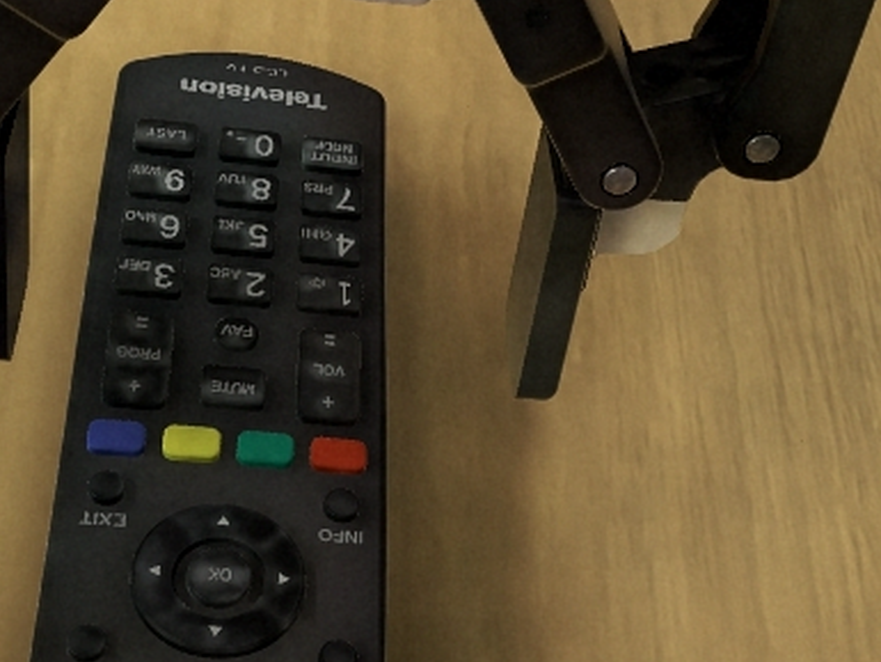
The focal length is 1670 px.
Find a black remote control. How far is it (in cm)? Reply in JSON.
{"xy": [195, 511], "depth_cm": 24.5}
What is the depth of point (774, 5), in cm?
20.9
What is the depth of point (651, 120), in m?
0.222
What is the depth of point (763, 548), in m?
0.291
